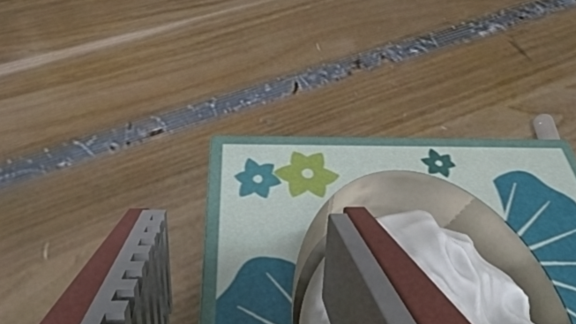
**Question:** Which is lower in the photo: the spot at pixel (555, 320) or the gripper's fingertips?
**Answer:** the spot at pixel (555, 320)

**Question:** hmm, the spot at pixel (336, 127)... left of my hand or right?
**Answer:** right

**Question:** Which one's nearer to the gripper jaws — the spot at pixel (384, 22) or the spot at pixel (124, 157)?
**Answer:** the spot at pixel (124, 157)

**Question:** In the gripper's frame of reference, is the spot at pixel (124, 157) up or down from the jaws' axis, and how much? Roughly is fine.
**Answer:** down: 0.04 meters

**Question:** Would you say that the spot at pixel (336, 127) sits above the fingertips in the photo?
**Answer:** yes

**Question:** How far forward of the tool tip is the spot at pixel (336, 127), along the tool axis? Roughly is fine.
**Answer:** ~0.21 meters

